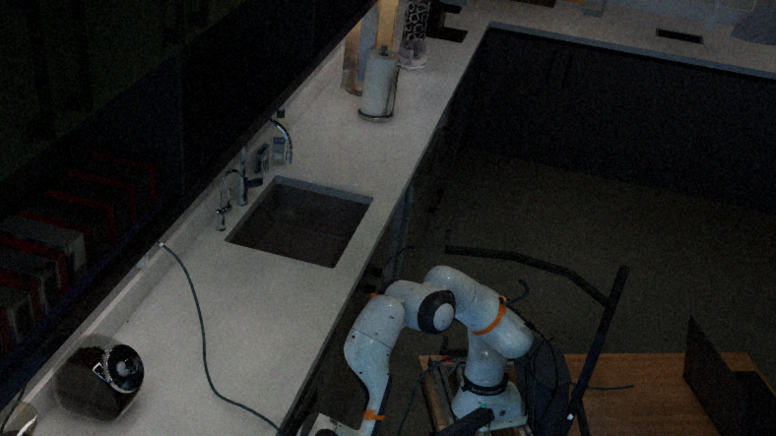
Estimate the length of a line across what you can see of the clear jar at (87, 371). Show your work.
Physical span: about 21.9 cm
Opposite edges: (65, 351), (127, 408)
Span in the image = sqrt((127 - 65)^2 + (408 - 351)^2) = 84 px
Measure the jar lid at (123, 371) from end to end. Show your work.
Physical span: about 12.9 cm
Opposite edges: (123, 344), (123, 392)
Span in the image = 392 - 344 = 48 px
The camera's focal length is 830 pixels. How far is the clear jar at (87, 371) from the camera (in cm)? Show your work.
Depth = focal length * physical span / span in the image = 830 * 21.9 / 84 = 216.4 cm
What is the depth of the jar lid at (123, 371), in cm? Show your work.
Depth = focal length * physical span / span in the image = 830 * 12.9 / 48 = 223.1 cm
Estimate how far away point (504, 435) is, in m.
2.470
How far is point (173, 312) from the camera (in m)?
2.599
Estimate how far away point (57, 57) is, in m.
1.309
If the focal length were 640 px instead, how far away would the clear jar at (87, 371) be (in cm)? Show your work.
Depth = focal length * physical span / span in the image = 640 * 21.9 / 84 = 166.9 cm
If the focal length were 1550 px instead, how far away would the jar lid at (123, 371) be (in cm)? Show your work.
Depth = focal length * physical span / span in the image = 1550 * 12.9 / 48 = 416.6 cm
